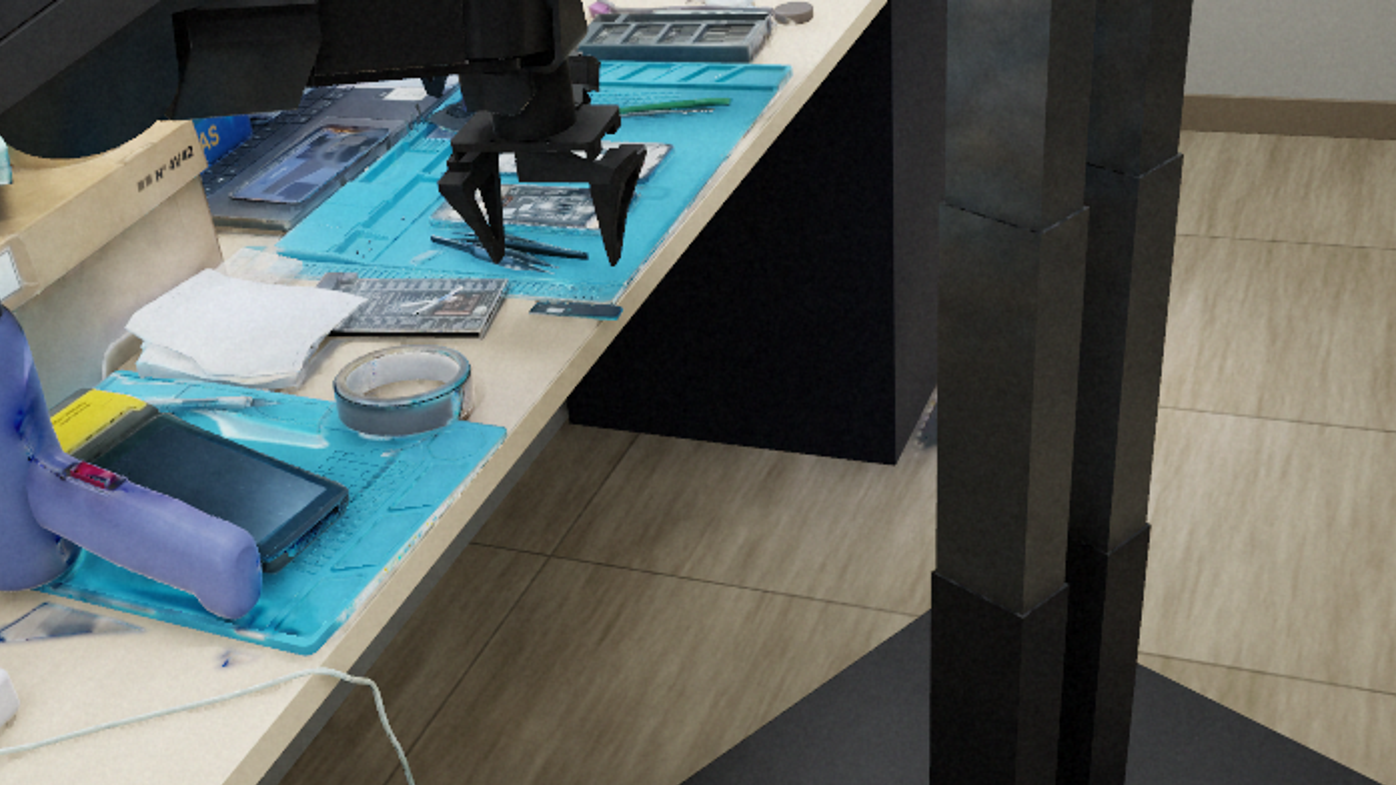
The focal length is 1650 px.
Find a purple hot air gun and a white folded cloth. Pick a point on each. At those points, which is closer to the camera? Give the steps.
Purple hot air gun: at (3, 413), depth ≈ 91.9 cm
White folded cloth: at (247, 339), depth ≈ 118.7 cm
Comparison: 91.9 < 118.7
Answer: purple hot air gun
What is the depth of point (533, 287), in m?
1.25
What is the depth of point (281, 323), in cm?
119.5
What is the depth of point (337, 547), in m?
0.99
